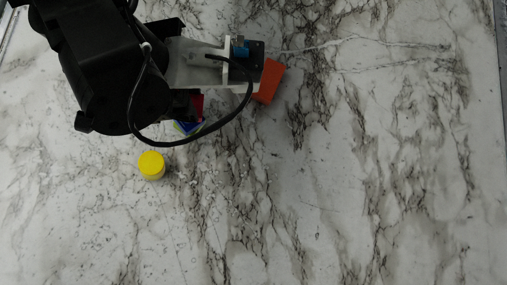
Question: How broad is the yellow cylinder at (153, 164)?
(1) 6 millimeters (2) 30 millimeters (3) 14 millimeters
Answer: (2)

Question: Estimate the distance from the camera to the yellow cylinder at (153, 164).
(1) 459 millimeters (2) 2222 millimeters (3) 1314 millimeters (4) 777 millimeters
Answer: (1)

